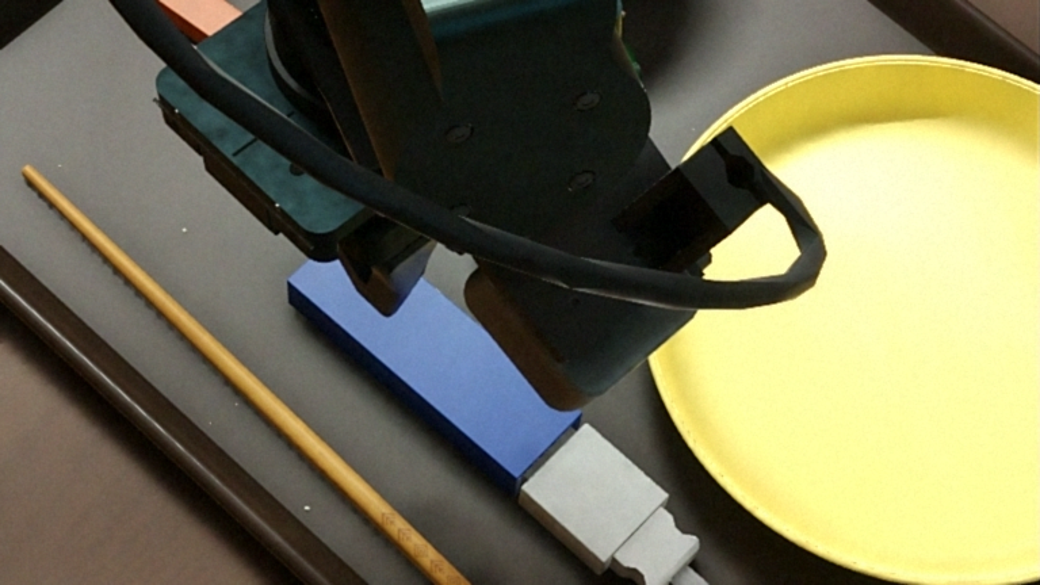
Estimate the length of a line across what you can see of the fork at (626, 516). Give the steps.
Physical size ~ 3.2 cm
Opposite edges: (585, 563), (656, 484)
Size in pixels = sqrt((656 - 585)**2 + (563 - 484)**2) = 106 px
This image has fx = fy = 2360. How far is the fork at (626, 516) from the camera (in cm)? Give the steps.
Depth = focal length * physical size / size in pixels = 2360 * 3.2 / 106 = 71.2 cm
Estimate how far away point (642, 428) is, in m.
0.731
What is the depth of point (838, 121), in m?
0.778
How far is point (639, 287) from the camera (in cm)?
41.7
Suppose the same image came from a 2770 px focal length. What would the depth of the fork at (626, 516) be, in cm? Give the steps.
Depth = focal length * physical size / size in pixels = 2770 * 3.2 / 106 = 83.6 cm
